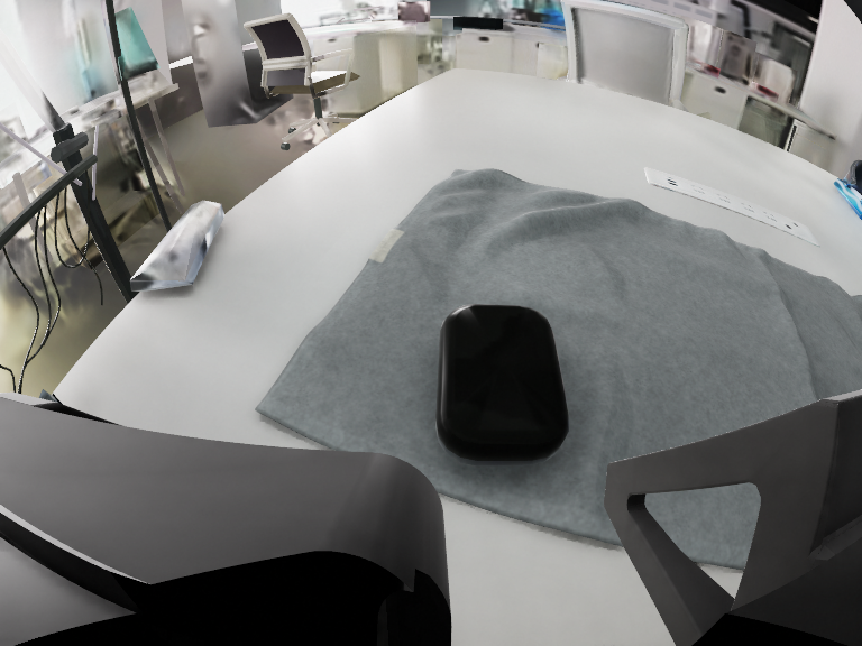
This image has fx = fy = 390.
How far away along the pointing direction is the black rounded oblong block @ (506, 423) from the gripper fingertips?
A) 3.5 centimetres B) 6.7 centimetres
B
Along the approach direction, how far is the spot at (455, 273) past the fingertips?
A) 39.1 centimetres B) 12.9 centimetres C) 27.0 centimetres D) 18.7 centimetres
D
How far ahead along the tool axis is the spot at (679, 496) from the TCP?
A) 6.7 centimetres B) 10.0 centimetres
A
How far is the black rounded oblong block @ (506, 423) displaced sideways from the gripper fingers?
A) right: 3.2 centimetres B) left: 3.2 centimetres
A
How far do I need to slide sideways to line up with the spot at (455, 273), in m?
right: 0.016 metres
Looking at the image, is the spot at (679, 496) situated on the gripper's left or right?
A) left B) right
B
